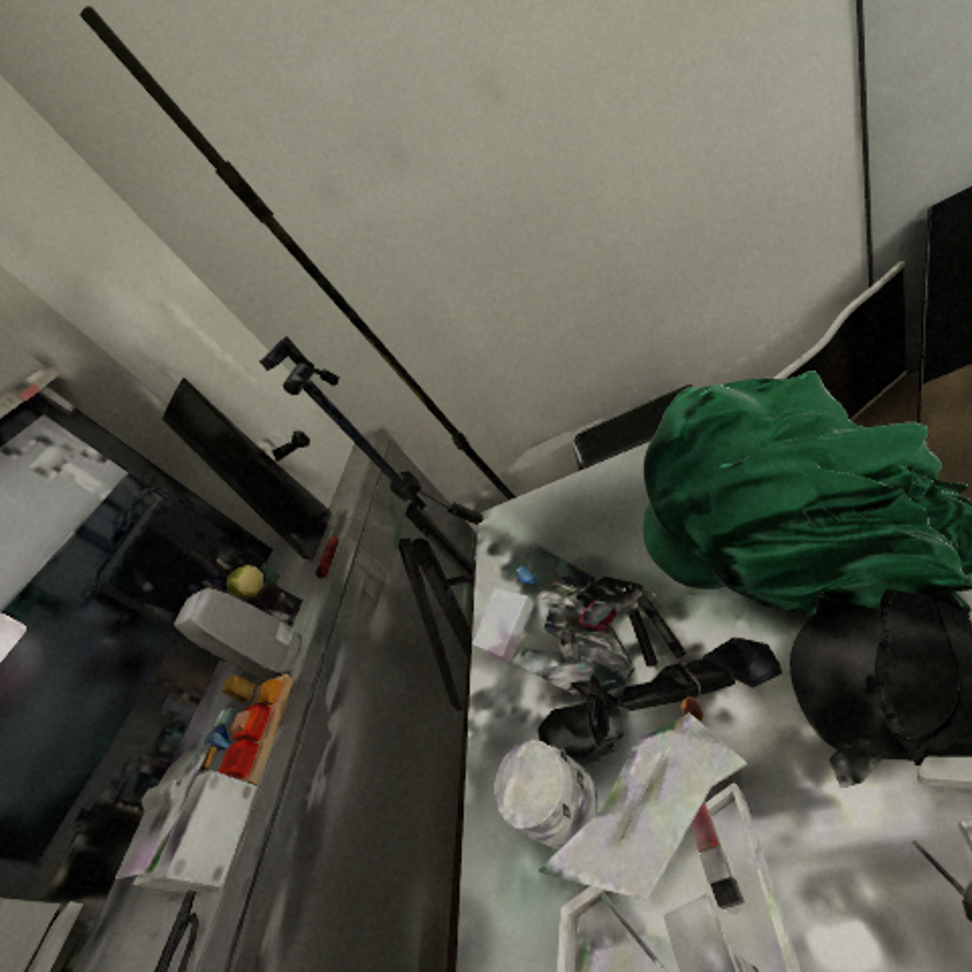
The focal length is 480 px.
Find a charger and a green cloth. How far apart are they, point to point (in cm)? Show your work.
Charger: pixel (954, 776), depth ≈ 49.3 cm
Green cloth: pixel (725, 464), depth ≈ 68.9 cm
Offset in the image plane ≈ 36.6 cm
Depth offset = 68.9 - 49.3 = 19.6 cm
Distance = √(offset in the image plane² + depth offset²) = √(36.6² + 19.6²) = 41.5 cm
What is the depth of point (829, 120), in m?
1.210
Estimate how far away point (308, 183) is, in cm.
124.9
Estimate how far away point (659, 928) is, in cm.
53.4
